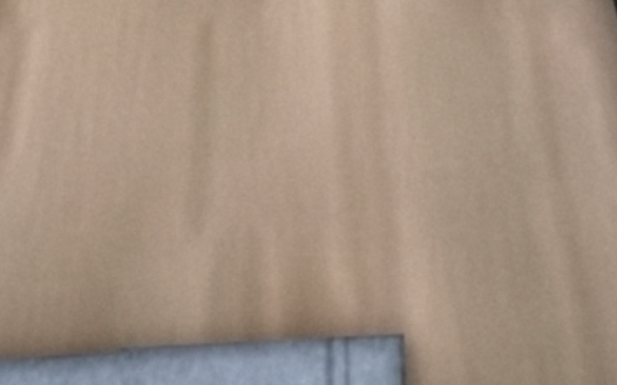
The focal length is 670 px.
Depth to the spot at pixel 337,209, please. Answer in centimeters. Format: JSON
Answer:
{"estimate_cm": 19.3}
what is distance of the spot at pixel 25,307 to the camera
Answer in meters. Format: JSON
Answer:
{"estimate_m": 0.206}
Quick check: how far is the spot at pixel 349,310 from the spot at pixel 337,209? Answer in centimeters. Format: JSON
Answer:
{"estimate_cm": 2.8}
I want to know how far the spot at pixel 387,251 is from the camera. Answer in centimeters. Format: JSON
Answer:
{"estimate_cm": 18.6}
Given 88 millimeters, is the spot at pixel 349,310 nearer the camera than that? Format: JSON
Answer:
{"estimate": false}
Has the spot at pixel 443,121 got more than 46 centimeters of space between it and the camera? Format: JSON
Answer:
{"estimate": false}
